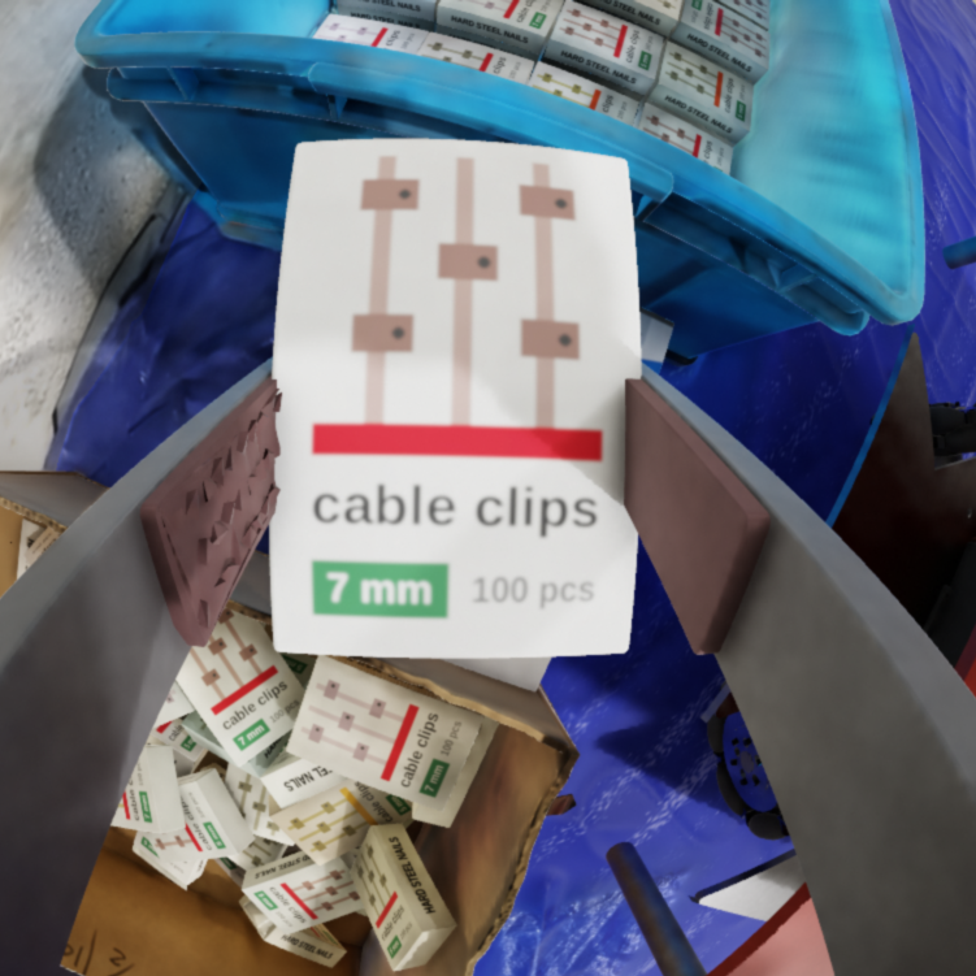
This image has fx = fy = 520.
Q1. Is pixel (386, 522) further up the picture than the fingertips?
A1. No.

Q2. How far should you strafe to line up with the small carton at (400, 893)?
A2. I'd say 1.3 inches left.

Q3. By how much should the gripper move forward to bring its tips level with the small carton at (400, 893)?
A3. Approximately 0.4 inches.

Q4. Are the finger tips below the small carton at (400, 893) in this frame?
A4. No.

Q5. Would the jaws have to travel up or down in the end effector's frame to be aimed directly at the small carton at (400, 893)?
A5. You'd move down.

